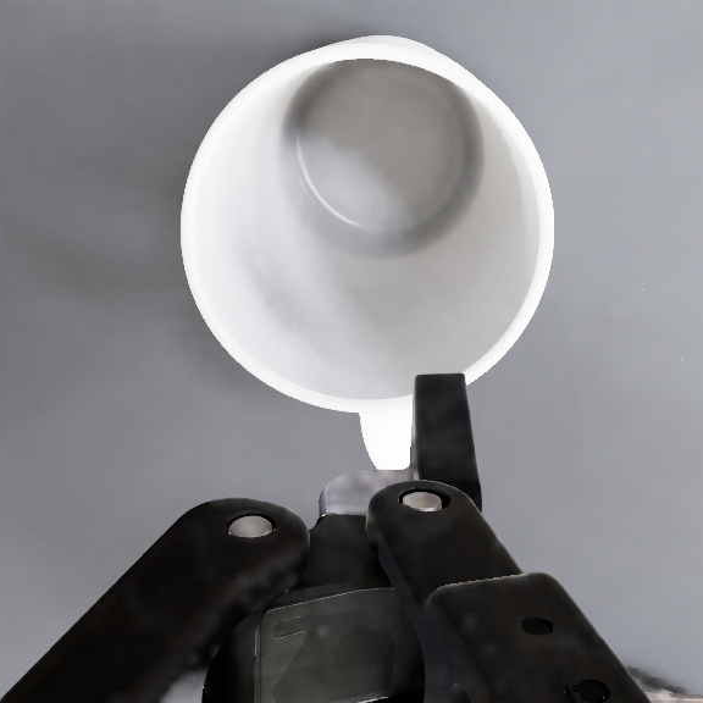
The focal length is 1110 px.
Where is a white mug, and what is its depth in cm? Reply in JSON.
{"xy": [431, 203], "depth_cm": 36.5}
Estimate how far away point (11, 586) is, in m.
0.43
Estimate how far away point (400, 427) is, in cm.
28.6
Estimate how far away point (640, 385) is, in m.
0.39
